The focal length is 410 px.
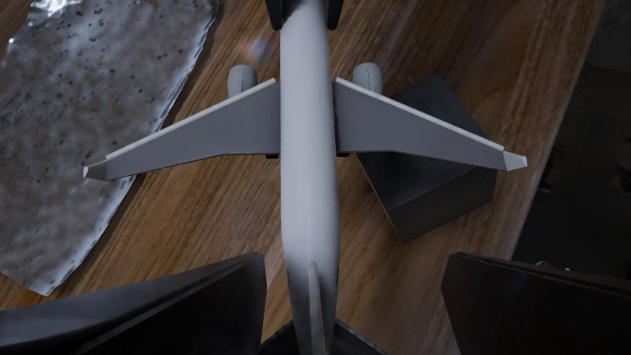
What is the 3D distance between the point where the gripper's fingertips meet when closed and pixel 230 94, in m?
0.07

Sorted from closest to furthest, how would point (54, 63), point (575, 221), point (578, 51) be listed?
point (578, 51) → point (54, 63) → point (575, 221)

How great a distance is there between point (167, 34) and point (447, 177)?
11.17 inches

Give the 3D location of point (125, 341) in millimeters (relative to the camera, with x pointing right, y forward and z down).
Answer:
(-13, 28, 11)

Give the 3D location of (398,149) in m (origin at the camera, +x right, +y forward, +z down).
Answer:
(0.024, 0.117, -0.008)

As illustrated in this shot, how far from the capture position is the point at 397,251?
0.22 meters

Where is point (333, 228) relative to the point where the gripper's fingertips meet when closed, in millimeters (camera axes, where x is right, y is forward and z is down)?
(-4, 8, -8)

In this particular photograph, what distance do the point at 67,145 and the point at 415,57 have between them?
0.911 ft

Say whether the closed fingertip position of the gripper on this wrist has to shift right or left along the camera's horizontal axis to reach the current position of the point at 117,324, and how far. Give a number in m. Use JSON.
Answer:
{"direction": "left", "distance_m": 0.023}

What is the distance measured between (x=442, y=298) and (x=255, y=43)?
227 mm

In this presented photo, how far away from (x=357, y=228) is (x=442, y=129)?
4.73 inches

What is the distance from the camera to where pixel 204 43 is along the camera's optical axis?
338 millimetres

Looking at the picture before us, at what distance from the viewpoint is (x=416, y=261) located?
21.4 cm

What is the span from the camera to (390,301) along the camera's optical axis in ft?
0.69

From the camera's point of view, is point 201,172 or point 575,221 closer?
point 201,172

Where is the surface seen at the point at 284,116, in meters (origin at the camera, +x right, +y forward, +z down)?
(-0.008, 0.114, -0.017)

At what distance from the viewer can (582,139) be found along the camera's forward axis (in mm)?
1037

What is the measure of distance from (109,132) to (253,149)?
25.6 cm

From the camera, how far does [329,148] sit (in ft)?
0.36

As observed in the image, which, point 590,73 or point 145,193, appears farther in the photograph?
point 590,73

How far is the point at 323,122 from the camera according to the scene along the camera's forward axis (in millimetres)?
111

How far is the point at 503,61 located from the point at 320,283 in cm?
21.1

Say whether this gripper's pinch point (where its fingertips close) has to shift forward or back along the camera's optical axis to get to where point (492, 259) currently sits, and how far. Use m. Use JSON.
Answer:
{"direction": "back", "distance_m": 0.020}

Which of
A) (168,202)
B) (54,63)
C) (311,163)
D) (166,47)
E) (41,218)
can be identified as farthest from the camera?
(54,63)

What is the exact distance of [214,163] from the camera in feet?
0.93

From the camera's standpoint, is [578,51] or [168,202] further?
[168,202]

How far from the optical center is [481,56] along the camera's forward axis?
252 millimetres
